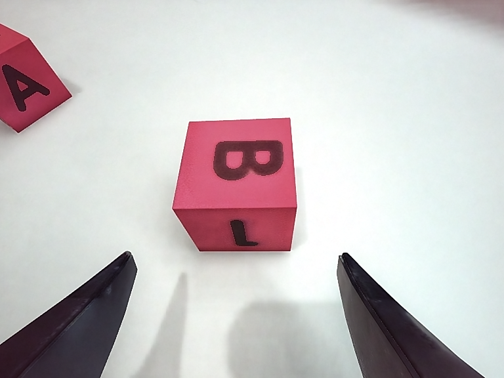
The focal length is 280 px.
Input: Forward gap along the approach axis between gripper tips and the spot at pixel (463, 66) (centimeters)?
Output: 17.2 cm.
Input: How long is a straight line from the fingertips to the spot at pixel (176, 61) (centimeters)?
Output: 21.7 cm.
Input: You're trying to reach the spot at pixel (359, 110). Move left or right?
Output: Right.
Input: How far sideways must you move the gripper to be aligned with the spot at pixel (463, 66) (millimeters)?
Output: Right: 172 mm.
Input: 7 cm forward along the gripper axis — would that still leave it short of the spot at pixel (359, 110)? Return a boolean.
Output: True
